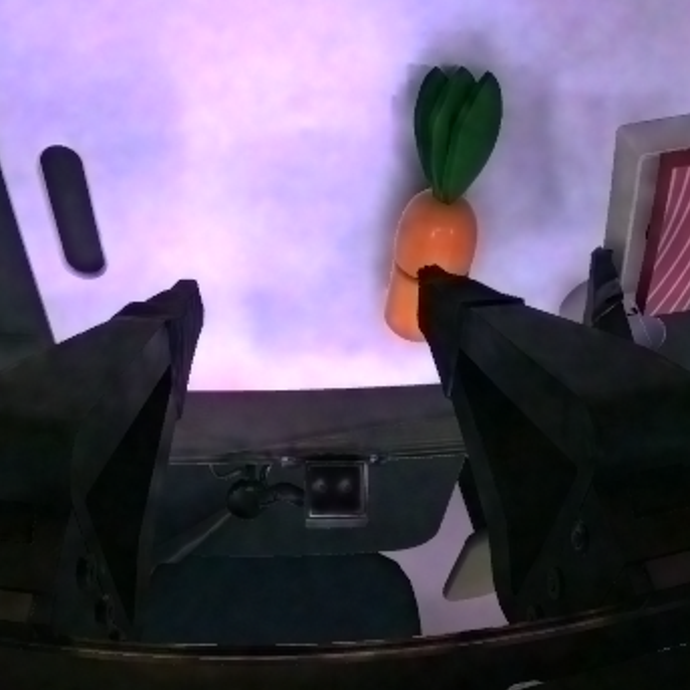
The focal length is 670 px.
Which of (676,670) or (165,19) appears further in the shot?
(165,19)

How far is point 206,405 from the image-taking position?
43.5 cm

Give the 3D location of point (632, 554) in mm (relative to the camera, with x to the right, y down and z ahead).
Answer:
(34, 26, 72)

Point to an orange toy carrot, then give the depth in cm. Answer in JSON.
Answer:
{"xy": [441, 121], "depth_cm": 26.2}

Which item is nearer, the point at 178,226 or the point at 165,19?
the point at 165,19

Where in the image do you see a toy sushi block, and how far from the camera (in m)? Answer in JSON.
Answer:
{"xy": [638, 159], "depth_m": 0.199}

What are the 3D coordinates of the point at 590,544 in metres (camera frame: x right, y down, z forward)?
(0.032, 0.027, 0.081)

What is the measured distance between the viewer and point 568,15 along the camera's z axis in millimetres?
251

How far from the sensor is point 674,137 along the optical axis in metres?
0.200

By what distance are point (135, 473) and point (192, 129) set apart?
0.204 m

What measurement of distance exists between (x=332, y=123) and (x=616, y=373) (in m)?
0.223

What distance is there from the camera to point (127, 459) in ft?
0.383

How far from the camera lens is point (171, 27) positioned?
242 millimetres

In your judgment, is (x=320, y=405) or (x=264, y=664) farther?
(x=320, y=405)

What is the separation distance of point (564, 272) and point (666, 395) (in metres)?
0.296

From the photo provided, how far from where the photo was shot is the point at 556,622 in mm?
71

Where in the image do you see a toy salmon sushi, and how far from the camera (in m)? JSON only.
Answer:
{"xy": [684, 280], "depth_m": 0.225}

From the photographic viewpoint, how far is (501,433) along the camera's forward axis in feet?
0.406

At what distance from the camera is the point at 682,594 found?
0.071 meters

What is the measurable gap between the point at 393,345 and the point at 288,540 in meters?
0.649
